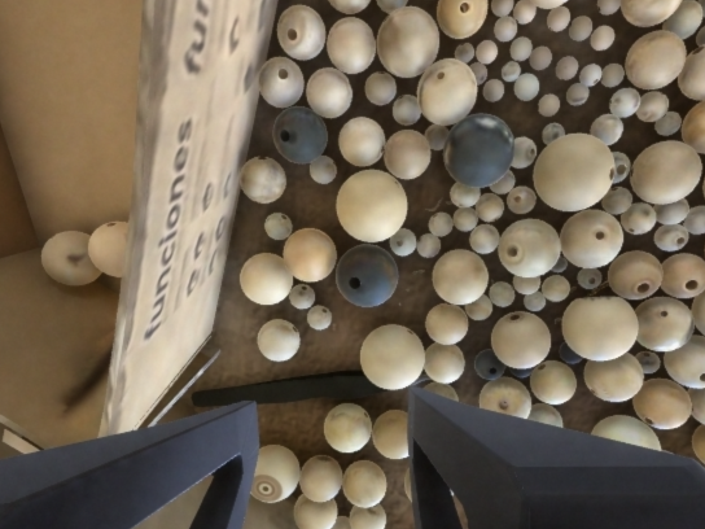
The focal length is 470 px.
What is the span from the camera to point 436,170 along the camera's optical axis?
0.21 m

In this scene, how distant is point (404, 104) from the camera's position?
195 mm

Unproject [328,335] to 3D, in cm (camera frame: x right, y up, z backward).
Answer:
(-1.2, -3.7, -23.9)

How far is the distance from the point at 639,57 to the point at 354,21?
106 mm

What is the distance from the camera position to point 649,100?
0.600ft

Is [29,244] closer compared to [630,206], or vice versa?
[630,206]

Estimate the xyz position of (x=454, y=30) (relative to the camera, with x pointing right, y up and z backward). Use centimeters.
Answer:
(3.9, 8.7, -18.4)

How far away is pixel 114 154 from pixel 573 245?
0.652 feet

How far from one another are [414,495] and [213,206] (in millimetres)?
137

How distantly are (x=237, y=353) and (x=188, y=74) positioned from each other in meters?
0.15

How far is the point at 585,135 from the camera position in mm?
180

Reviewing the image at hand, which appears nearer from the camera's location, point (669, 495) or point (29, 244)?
point (669, 495)

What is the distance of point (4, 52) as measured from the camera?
0.21 meters

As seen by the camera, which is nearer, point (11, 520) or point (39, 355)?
point (11, 520)

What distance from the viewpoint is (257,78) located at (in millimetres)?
205

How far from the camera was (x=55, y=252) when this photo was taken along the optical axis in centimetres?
20.5

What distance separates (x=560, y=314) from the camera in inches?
8.59
